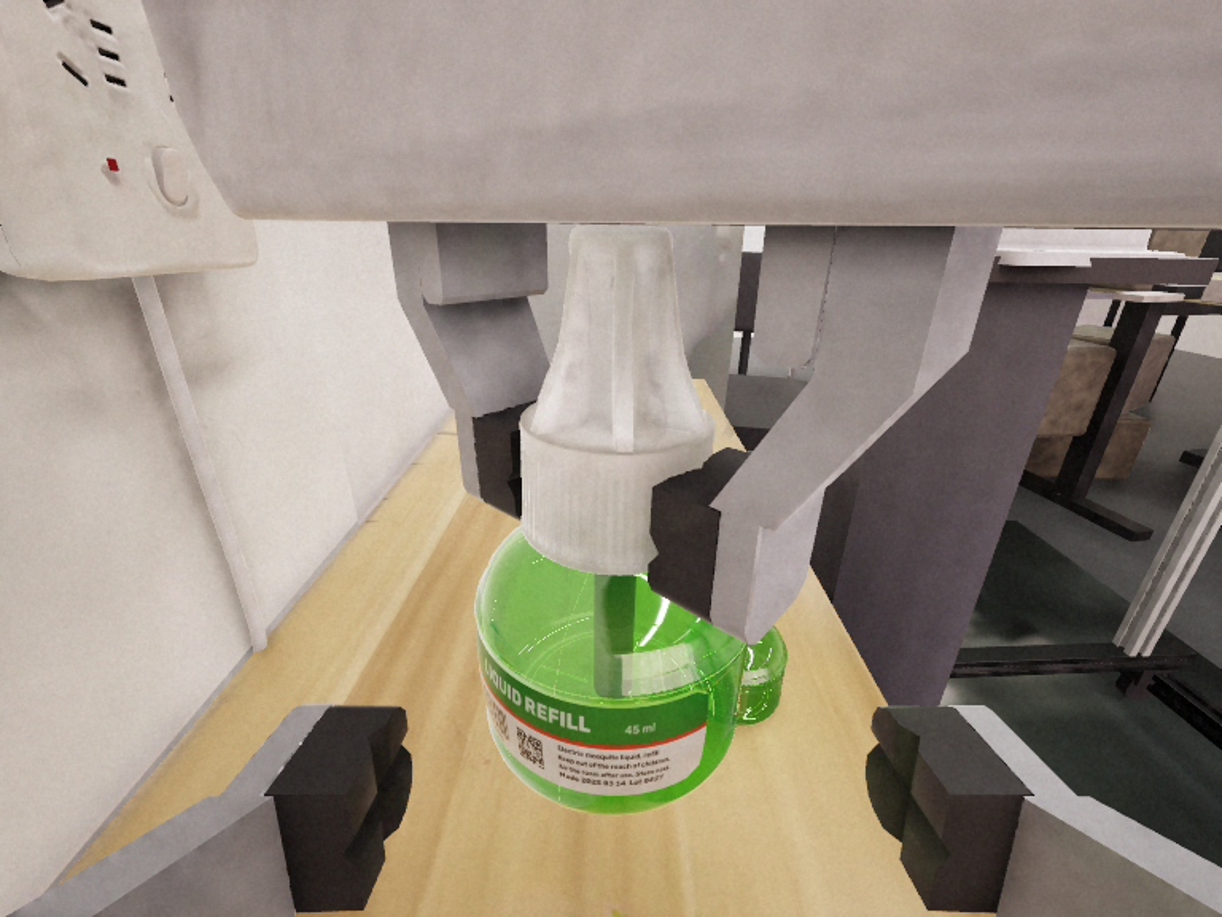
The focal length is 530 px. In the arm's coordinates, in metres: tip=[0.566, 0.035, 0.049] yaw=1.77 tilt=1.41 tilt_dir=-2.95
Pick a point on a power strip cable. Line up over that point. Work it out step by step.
Power strip cable: pixel (150, 293)
Going straight down, the gripper lands at: (637, 770)
Offset right in the picture: about -0.175 m
Offset up in the picture: about 0.148 m
Picture right, in the arm's axes = (cos(yaw), sin(yaw)) = (cos(1.77), sin(1.77)) = (-0.198, 0.980)
Picture up, in the arm's axes = (-sin(yaw), cos(yaw)) = (-0.980, -0.198)
Move = offset right * picture right + offset up * picture up = -0.175 * (-0.198, 0.980) + 0.148 * (-0.980, -0.198) = (-0.110, -0.201) m
Target = tip + move = (0.566, 0.035) + (-0.110, -0.201) = (0.456, -0.166) m
Length of the move = sqrt((-0.110)^2 + (-0.201)^2) = 0.229 m
Lined up before the move (within 0.02 m)? 0.229 >= 0.02, so no
